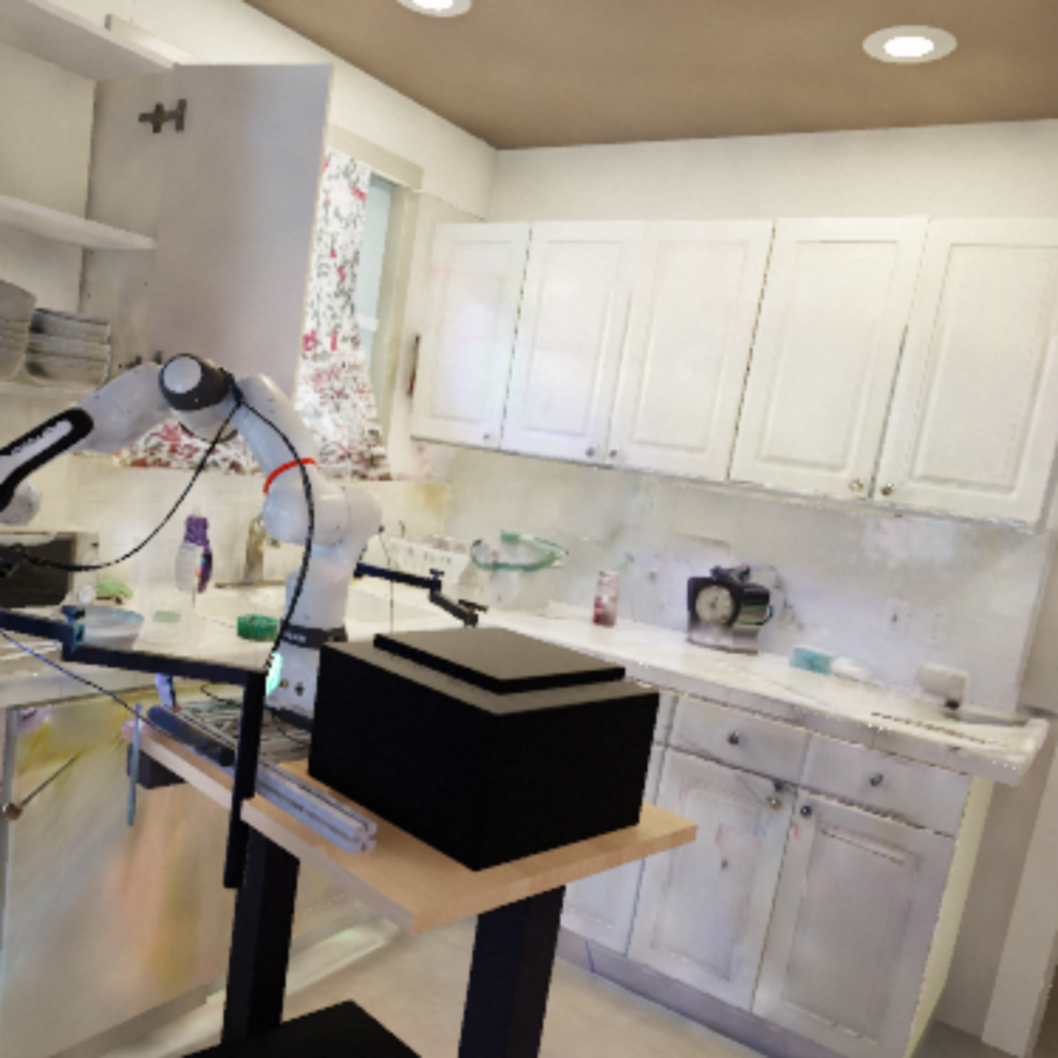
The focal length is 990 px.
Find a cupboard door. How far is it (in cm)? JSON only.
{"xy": [691, 420], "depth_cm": 282.9}
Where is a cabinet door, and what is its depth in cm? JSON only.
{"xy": [267, 227], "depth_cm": 203.4}
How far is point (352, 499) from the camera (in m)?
1.72
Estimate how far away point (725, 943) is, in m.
2.53
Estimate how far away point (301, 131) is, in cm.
198.5
